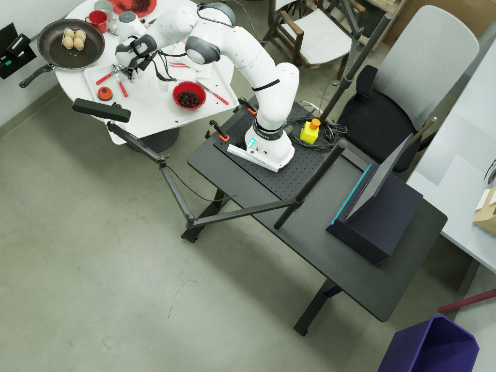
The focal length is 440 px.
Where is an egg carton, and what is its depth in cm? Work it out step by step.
Location: (80, 38)
Endpoints: (72, 47), (76, 28)
Span in the image = sqrt((76 - 72)**2 + (47 - 28)**2) = 19 px
Physical span ~ 10.0 cm
Distance = focal length * physical span / span in the image = 440 * 10.0 / 19 = 231.6 cm
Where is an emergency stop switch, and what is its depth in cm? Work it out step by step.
Location: (311, 130)
Endpoints: (305, 141), (316, 118)
Span in the image = sqrt((316 - 305)**2 + (141 - 118)**2) = 25 px
Physical span ~ 11.2 cm
Distance = focal length * physical span / span in the image = 440 * 11.2 / 25 = 197.1 cm
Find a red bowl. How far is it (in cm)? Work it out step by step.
Location: (191, 85)
Endpoints: (172, 95), (206, 95)
Span in the image = 206 - 172 = 34 px
Physical span ~ 16.3 cm
Distance = focal length * physical span / span in the image = 440 * 16.3 / 34 = 210.9 cm
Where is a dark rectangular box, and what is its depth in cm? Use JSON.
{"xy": [369, 203], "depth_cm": 175.7}
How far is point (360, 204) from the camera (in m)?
1.593
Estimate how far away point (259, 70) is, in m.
1.463
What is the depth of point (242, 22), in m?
3.456
